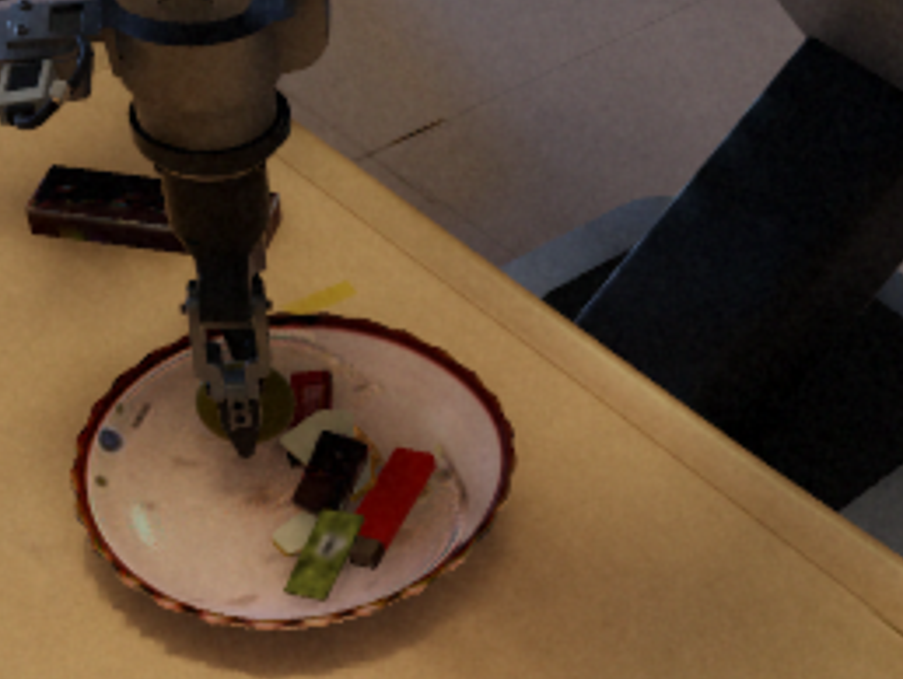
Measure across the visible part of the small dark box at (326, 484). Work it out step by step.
Actual size ≈ 4.6 cm
Endpoints: (314, 514), (348, 437)
Size in pixels = √((348 - 314)² + (514 - 437)²) = 84 px
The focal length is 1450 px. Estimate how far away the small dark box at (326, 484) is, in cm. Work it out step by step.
Distance = focal length × actual size / size in pixels = 1450 × 4.6 / 84 = 79.4 cm
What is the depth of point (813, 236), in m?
1.024
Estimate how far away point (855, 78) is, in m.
1.045
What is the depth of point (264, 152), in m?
0.663
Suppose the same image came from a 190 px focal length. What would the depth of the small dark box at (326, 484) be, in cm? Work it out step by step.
Distance = focal length × actual size / size in pixels = 190 × 4.6 / 84 = 10.4 cm
